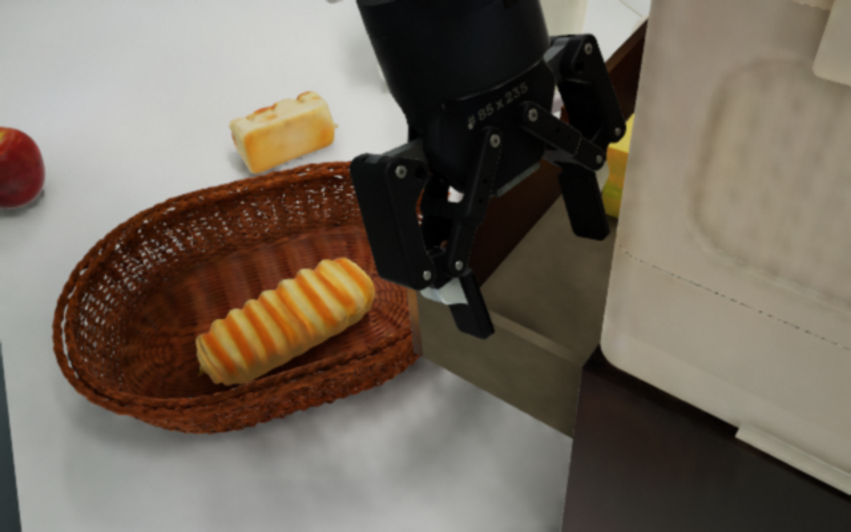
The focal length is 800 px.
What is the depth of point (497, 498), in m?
0.583
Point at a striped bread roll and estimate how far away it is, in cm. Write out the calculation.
Pixel: (313, 297)
Endpoints: (198, 369), (366, 275)
Apparent size = sqrt((366 - 198)**2 + (369 - 275)**2) = 193 px
Actual size ~ 15.5 cm
Depth = focal length * actual size / apparent size = 800 * 15.5 / 193 = 64.2 cm
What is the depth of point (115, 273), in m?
0.700
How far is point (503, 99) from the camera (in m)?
0.360
